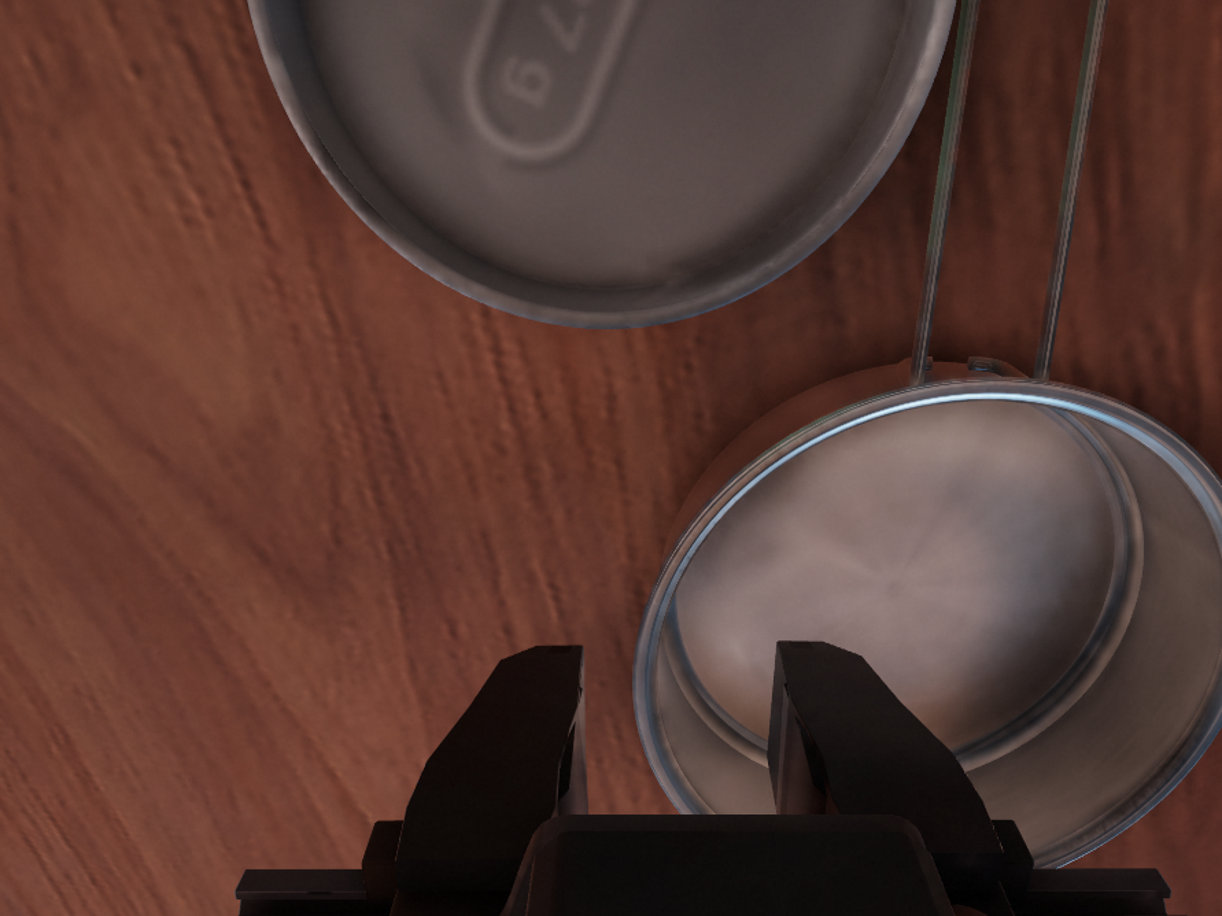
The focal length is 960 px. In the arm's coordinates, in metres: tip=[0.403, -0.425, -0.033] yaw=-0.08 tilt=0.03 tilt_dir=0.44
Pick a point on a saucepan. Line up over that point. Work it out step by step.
Saucepan: pixel (971, 582)
Spot straight below the gripper: (665, 581)
Gap right in the picture ~ 0.056 m
Gap up in the picture ~ -0.002 m
Picture right, in the arm's axes = (cos(yaw), sin(yaw)) = (cos(-0.08), sin(-0.08)) = (0.997, -0.080)
Picture up, in the arm's axes = (-sin(yaw), cos(yaw)) = (0.080, 0.997)
Move = gap right * picture right + gap up * picture up = 0.056 * (0.997, -0.080) + (-0.002) * (0.080, 0.997) = (0.056, -0.006) m
Goal = tip + move = (0.403, -0.425) + (0.056, -0.006) = (0.459, -0.431) m
Distance to move = sqrt(0.056**2 + (-0.006)**2) = 0.056 m
Lined up already (within 0.02 m)? 0.056 >= 0.02, so no
